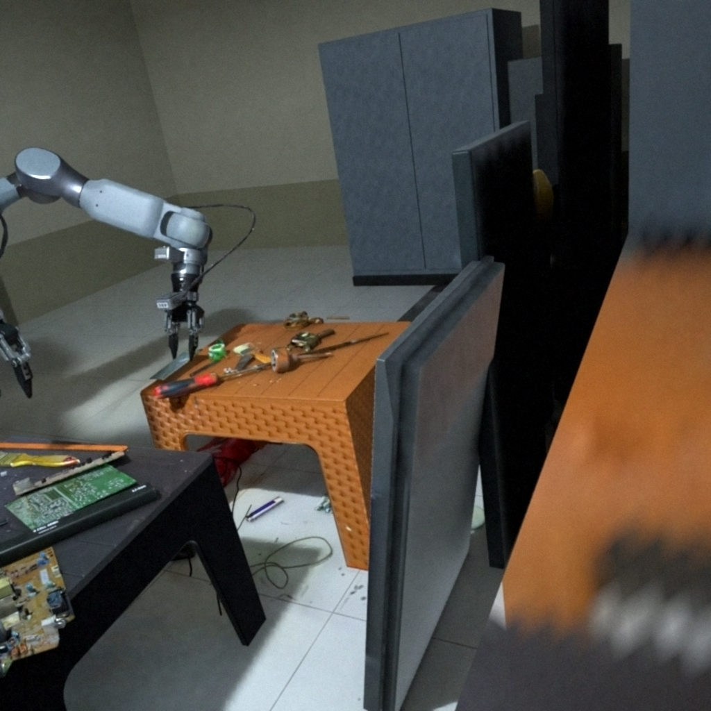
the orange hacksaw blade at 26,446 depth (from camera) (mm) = 1228
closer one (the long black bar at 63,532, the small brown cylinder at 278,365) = long black bar
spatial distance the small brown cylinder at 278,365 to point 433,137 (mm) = 1824
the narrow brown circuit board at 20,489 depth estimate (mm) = 1046
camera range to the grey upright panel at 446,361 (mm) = 828
